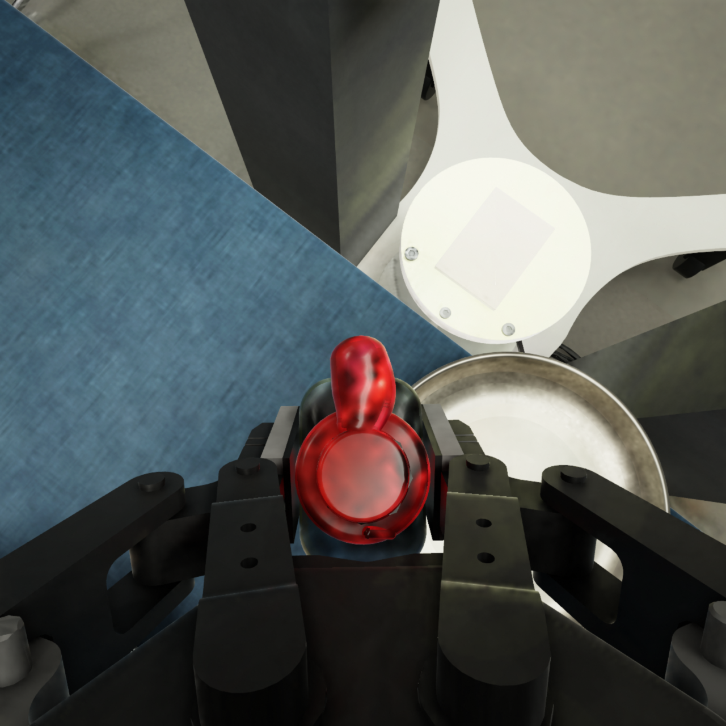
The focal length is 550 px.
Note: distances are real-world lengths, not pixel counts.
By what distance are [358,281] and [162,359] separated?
0.334 feet

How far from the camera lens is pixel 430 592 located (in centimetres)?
7.9

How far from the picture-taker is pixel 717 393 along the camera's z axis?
422 mm

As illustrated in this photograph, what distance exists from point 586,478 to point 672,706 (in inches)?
2.05

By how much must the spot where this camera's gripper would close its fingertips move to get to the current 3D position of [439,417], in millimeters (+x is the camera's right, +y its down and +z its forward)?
(21, -9, -10)

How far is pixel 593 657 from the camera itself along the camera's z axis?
0.223 feet

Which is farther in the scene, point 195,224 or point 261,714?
point 195,224

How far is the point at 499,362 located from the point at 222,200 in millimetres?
159

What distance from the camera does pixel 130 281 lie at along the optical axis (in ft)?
0.88

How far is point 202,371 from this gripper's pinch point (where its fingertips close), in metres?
0.13

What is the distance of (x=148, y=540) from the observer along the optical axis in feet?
0.35

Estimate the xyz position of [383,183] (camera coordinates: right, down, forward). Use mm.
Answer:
(25, -216, 655)

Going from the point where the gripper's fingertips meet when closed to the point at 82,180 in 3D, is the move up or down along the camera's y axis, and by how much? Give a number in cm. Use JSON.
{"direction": "up", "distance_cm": 11.5}

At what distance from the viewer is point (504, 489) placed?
10.6 centimetres

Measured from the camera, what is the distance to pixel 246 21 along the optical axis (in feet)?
1.23

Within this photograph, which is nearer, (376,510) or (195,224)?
(376,510)

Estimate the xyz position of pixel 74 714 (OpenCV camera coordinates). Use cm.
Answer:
(-3.2, 3.9, 6.1)

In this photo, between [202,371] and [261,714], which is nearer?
[261,714]

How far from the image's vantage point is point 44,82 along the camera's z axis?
28.3 centimetres

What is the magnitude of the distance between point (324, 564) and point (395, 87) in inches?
18.94

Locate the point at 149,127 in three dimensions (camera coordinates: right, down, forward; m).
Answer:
(-0.110, -0.121, 0.280)

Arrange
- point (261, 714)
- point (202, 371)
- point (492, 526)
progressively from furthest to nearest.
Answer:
point (202, 371)
point (492, 526)
point (261, 714)

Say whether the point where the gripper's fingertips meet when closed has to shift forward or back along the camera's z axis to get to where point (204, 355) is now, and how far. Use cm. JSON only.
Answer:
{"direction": "forward", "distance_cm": 10.7}

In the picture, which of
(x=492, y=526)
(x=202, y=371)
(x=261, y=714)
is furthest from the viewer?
(x=202, y=371)

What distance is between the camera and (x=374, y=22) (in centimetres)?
36.7

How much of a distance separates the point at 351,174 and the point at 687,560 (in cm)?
50.1

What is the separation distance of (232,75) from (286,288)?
29.1 cm
